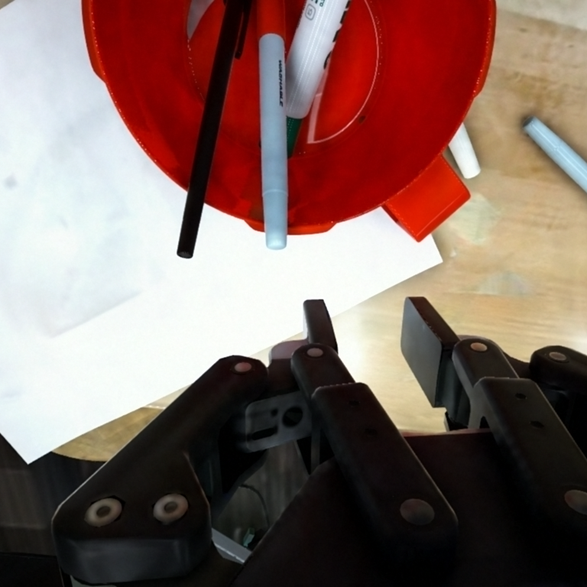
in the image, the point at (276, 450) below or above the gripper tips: below
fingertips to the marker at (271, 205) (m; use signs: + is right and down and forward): [-0.03, -0.04, 0.03]
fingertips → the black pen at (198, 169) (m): 0.08
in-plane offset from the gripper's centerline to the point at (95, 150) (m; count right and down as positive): [-0.12, -0.05]
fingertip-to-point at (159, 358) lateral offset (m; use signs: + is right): -0.10
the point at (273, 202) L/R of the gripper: left
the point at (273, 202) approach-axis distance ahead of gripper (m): 0.03
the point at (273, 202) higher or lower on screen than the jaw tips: higher
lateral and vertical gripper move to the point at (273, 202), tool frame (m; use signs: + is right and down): [-0.03, -0.04]
